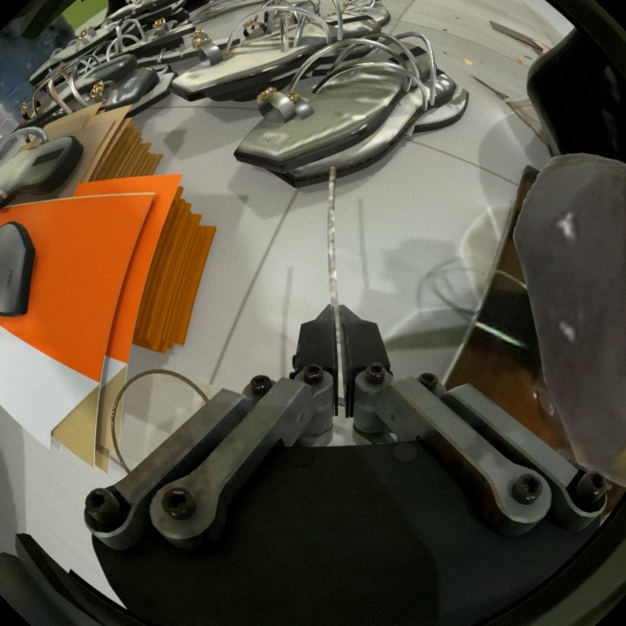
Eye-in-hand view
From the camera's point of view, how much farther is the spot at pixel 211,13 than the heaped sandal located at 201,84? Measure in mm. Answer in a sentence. Taking the heaped sandal located at 201,84 as the reference, the spot at pixel 211,13 is farther away by 167 millimetres.
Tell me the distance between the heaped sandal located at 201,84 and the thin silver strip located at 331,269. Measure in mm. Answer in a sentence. The straight-line distance between the heaped sandal located at 201,84 and the thin silver strip located at 331,269 is 235 millimetres.
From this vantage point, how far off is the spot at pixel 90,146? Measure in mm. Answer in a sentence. Measured from the camera, the spot at pixel 90,146 is 182 millimetres away.
